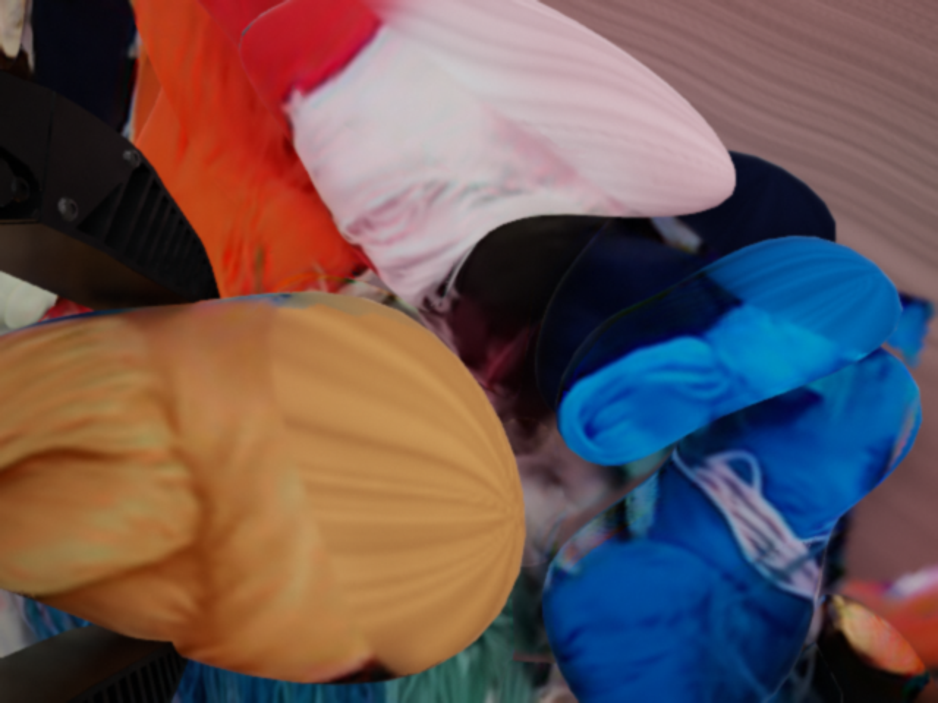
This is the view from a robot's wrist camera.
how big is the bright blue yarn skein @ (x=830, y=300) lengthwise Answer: approx. 4.9 in
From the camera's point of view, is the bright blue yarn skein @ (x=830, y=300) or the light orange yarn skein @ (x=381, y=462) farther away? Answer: the bright blue yarn skein
